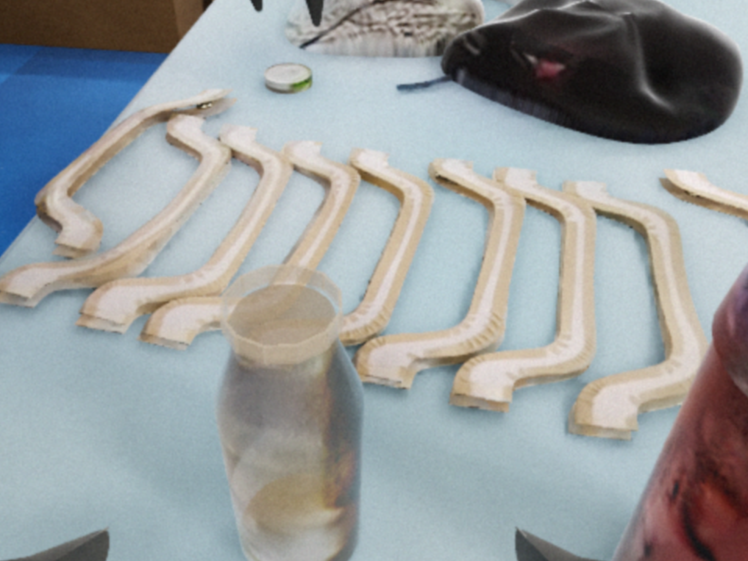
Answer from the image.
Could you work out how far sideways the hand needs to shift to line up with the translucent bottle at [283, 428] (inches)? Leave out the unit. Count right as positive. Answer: -0.6
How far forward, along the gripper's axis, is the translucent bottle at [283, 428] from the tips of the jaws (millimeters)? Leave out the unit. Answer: 80
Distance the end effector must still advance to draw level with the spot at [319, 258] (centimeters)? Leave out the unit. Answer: 34.1
